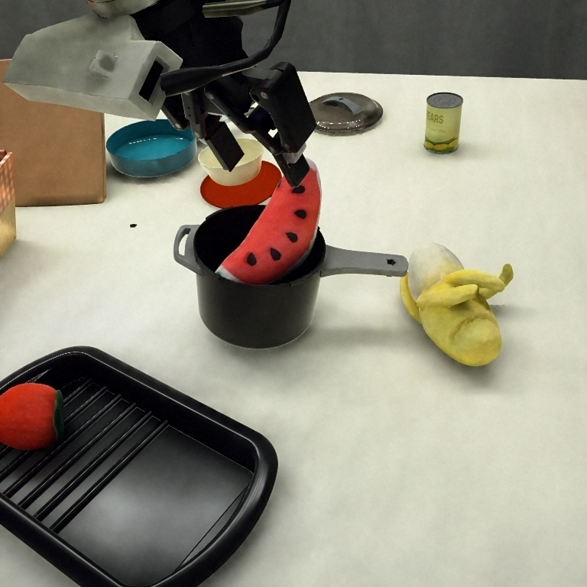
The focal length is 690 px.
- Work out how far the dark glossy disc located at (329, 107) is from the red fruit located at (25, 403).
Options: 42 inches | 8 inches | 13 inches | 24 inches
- 24 inches
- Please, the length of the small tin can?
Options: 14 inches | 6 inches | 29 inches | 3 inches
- 3 inches
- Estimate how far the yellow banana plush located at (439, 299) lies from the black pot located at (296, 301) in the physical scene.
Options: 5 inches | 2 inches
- 5 inches
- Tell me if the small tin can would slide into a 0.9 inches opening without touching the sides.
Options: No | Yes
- No
